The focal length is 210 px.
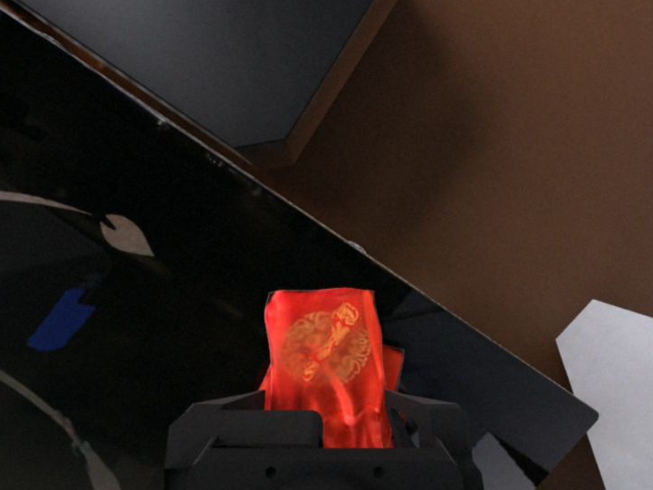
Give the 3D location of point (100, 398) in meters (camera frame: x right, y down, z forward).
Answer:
(-0.215, 0.146, 0.199)

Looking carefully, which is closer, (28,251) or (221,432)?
(221,432)

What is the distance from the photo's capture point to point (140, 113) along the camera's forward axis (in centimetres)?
16.5

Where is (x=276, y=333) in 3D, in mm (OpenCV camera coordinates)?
(-45, 79, 188)

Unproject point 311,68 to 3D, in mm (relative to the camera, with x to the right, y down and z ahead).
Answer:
(-26, -281, 342)

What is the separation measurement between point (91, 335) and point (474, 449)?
0.423m

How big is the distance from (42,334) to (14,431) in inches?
4.15

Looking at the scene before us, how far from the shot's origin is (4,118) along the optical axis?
6.18 inches

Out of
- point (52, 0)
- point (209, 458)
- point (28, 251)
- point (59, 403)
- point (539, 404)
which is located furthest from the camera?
point (52, 0)

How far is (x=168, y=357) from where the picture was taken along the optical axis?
19.9 cm

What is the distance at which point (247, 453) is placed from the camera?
0.082m

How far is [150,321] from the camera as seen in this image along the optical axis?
0.192m

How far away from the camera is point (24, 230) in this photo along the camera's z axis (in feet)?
0.559

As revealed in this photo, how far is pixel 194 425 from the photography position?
9.9 centimetres

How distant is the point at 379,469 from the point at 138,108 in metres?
0.267

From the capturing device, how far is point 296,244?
19.4 centimetres

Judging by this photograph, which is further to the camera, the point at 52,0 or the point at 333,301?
the point at 52,0

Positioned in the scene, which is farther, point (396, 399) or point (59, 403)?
point (59, 403)

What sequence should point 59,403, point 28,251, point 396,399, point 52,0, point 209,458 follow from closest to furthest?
1. point 209,458
2. point 396,399
3. point 28,251
4. point 59,403
5. point 52,0

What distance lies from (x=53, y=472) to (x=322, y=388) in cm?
28.8

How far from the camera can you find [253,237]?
18.9 cm

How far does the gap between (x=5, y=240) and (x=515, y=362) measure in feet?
1.618

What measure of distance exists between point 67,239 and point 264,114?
11.47 inches
